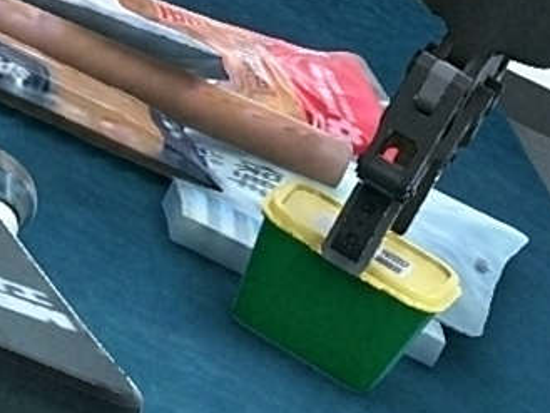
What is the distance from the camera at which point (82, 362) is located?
110.6 cm

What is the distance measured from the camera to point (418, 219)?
5.484ft

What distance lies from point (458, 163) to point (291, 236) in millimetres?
517

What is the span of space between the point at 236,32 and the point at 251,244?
12.97 inches

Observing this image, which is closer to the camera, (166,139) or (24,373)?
(24,373)

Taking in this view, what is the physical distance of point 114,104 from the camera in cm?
157.5

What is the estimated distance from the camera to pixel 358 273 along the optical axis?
1.394 metres

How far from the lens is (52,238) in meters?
1.416

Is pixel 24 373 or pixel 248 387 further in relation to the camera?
pixel 248 387

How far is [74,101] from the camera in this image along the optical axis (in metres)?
1.555

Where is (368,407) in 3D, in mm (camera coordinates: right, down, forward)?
(42, 89, 1424)

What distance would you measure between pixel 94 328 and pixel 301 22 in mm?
734

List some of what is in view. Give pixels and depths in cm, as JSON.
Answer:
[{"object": "yellow lidded container", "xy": [358, 328], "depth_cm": 141.7}]

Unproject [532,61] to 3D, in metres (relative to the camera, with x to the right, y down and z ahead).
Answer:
(0.112, -0.063, 1.385)

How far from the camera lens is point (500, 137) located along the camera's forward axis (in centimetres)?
203.3

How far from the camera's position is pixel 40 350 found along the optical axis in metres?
1.094

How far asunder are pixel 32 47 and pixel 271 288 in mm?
258
